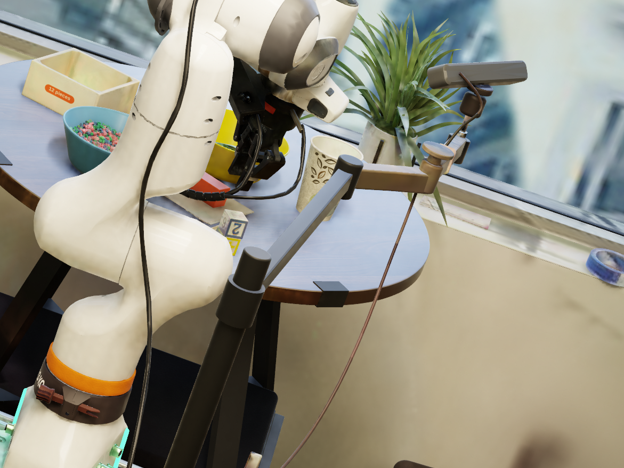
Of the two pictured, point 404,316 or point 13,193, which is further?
point 404,316

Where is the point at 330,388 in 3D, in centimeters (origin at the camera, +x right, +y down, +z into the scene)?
(3.5, 30.2, 449.0)

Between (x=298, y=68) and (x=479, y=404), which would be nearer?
(x=298, y=68)

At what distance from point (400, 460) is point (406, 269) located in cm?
99.3

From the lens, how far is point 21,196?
334.1cm

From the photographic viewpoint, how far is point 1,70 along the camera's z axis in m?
3.723

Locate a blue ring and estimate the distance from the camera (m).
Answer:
(606, 256), 4.417 m

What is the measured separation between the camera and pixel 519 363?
4.438 meters

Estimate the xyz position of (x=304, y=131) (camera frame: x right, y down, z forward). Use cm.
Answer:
(-1.1, -14.6, 327.6)

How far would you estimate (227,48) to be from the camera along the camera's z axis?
108.80 inches

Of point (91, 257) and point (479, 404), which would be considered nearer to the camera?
point (91, 257)

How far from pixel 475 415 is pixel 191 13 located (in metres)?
1.940

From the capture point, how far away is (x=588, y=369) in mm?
4431

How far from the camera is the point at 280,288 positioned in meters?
3.323

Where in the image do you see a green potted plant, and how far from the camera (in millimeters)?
[385,144], 4295 millimeters

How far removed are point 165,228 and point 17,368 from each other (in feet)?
3.083

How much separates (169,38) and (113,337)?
397 millimetres

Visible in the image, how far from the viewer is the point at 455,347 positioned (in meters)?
4.435

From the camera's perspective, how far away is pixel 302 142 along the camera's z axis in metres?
3.270
